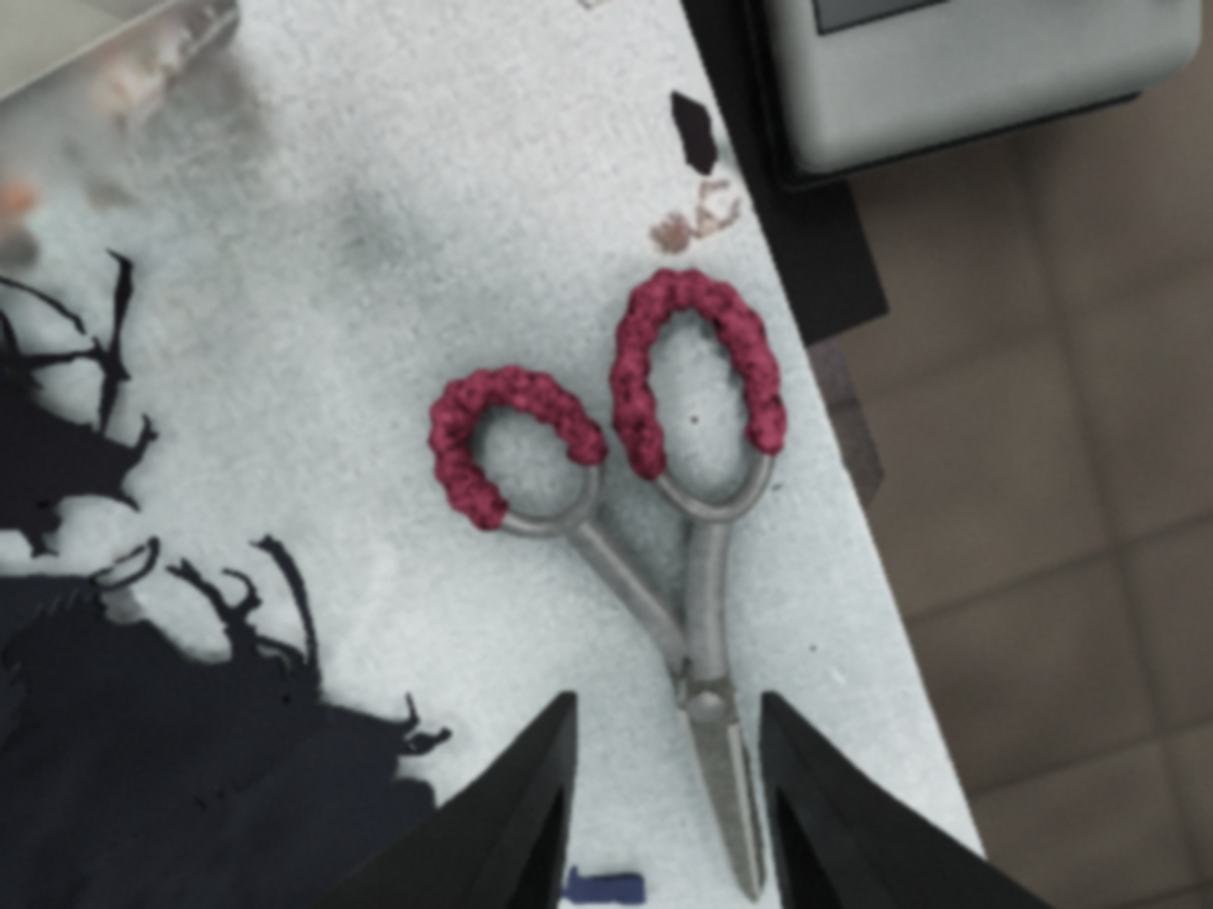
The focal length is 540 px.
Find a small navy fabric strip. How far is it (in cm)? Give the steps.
Location: (581, 885)
Endpoints: (566, 885), (643, 885)
Span in pixels = 643 - 566 = 77 px
True span ≈ 2.7 cm
Distance from the camera = focal length × true span / span in pixels = 540 × 2.7 / 77 = 18.9 cm
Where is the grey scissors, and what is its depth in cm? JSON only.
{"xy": [726, 776], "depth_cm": 16.7}
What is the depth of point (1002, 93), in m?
0.620
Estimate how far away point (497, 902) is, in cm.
5.7
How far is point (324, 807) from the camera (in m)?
0.162
